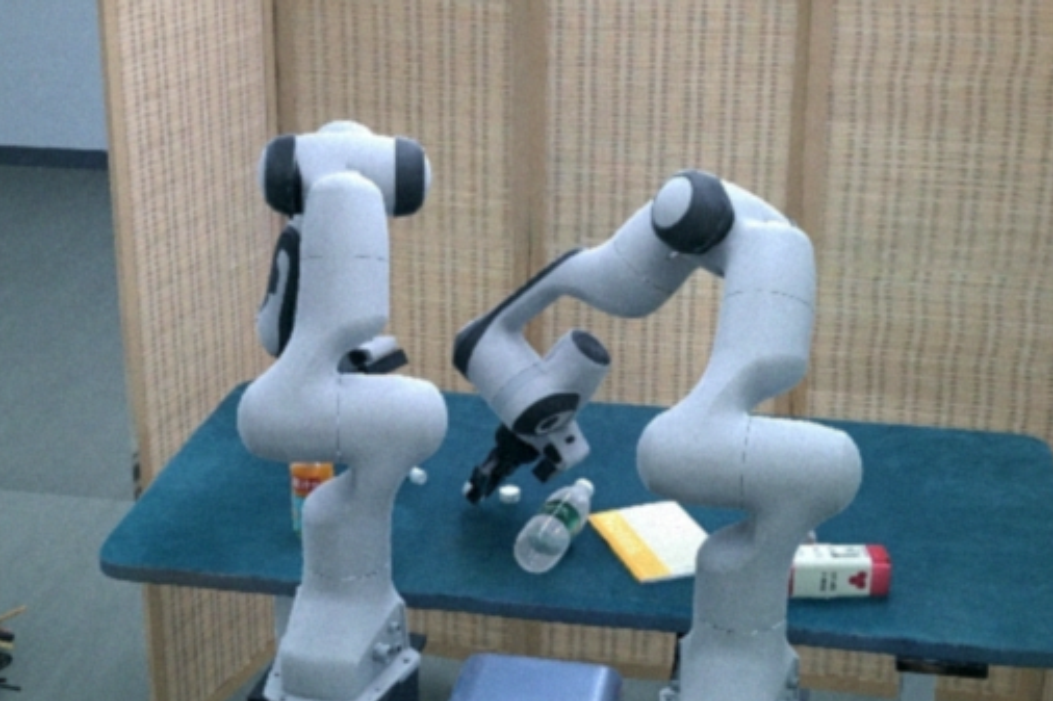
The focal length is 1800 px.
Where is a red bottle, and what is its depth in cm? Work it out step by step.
Location: (831, 575)
Edges: (839, 544), (839, 596)
Size in the image = 596 - 544 = 52 px
Actual size ≈ 7.2 cm
Depth = focal length · actual size / size in the image = 1800 · 7.2 / 52 = 249.2 cm
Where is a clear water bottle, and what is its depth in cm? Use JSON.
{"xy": [535, 548], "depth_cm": 251.7}
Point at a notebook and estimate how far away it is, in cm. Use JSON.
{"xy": [671, 529], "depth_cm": 264.2}
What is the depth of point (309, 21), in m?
3.29
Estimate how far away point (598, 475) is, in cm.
283.1
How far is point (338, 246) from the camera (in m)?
2.17
